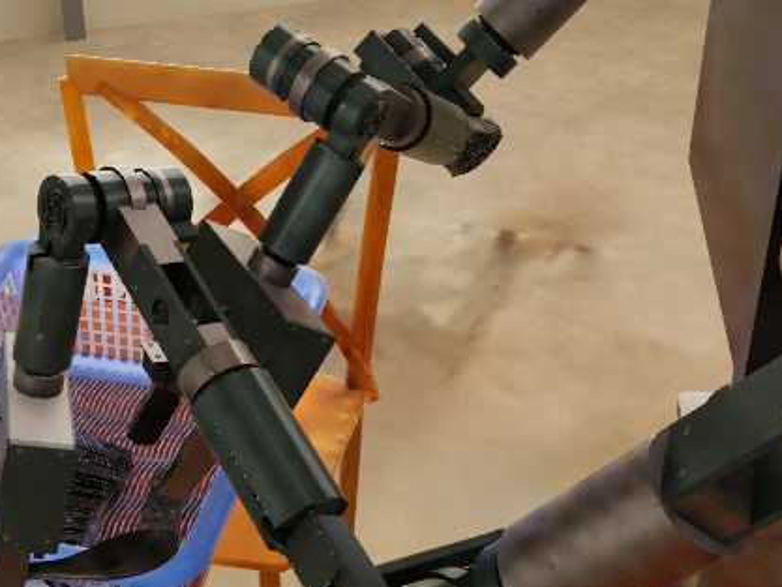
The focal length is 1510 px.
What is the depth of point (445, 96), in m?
1.30
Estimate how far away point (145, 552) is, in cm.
109.2
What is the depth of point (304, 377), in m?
1.00
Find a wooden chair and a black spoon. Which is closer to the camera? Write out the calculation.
Wooden chair: at (117, 77), depth ≈ 198.1 cm
Black spoon: at (130, 556), depth ≈ 109.3 cm
Comparison: 109.3 < 198.1
Closer: black spoon
